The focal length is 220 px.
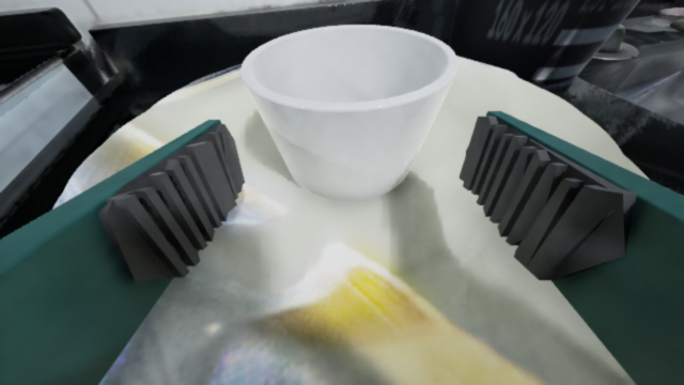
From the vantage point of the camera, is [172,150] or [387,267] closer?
[172,150]

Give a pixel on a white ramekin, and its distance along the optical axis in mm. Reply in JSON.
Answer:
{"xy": [361, 78], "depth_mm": 126}

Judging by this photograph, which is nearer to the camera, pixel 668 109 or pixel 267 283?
pixel 267 283

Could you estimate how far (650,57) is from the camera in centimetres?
32.3

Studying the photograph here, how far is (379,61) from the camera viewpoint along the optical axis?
11.7cm

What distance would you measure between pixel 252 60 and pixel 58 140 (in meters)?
0.229

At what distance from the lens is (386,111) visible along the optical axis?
0.063 m

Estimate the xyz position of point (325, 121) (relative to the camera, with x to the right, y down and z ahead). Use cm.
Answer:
(-0.5, -2.1, 6.5)

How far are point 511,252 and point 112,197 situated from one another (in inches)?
4.17

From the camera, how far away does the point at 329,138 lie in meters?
0.071

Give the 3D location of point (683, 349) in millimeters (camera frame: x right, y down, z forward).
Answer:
(45, 21, 30)

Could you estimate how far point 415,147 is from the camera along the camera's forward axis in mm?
87

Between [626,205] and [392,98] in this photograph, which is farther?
[392,98]

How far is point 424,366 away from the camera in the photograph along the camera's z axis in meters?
0.054

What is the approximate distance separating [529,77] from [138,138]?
333 mm

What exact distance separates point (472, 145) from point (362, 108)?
40 mm

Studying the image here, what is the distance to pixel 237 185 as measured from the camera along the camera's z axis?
0.262 ft

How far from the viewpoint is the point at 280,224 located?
0.316 ft
